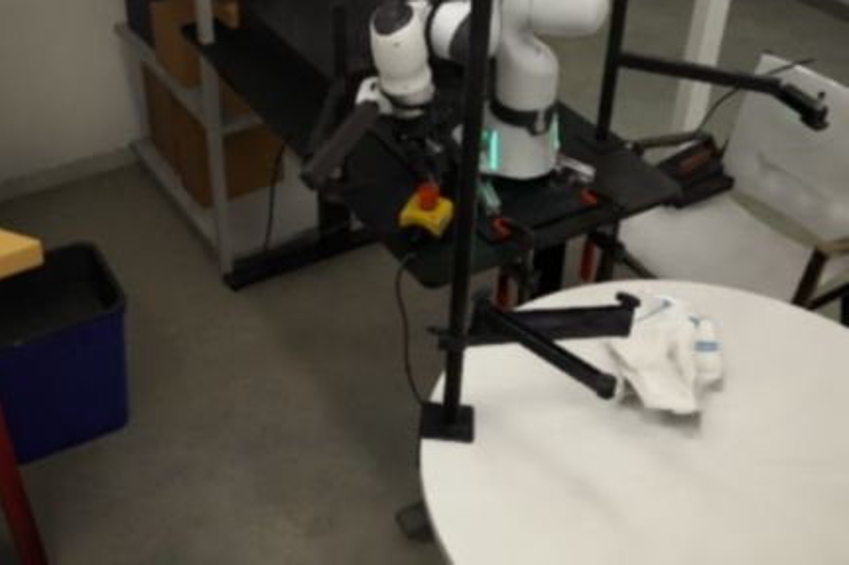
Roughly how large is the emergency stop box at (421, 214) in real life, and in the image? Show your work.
Physical size ≈ 9.5 cm
Endpoints: (405, 204), (448, 230)
Size in the image = sqrt((448 - 405)^2 + (230 - 204)^2) = 50 px
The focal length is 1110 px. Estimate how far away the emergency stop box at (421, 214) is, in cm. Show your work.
Depth = focal length * physical size / size in the image = 1110 * 9.5 / 50 = 210.9 cm
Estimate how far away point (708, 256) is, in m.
2.610
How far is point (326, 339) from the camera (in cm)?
295.5
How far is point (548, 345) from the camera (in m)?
1.561
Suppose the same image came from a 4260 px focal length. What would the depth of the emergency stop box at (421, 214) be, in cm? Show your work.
Depth = focal length * physical size / size in the image = 4260 * 9.5 / 50 = 809.4 cm
